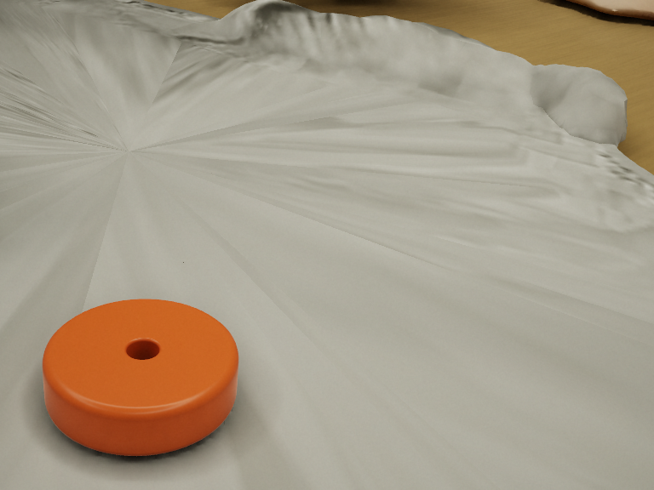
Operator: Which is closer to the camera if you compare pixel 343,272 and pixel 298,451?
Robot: Pixel 298,451.
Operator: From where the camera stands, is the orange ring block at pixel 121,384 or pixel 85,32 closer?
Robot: The orange ring block at pixel 121,384.
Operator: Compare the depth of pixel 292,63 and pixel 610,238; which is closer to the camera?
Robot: Pixel 610,238.
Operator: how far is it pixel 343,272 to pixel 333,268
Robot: 3 millimetres.
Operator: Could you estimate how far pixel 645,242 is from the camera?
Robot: 246 millimetres.
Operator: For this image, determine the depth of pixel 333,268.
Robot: 215 millimetres.
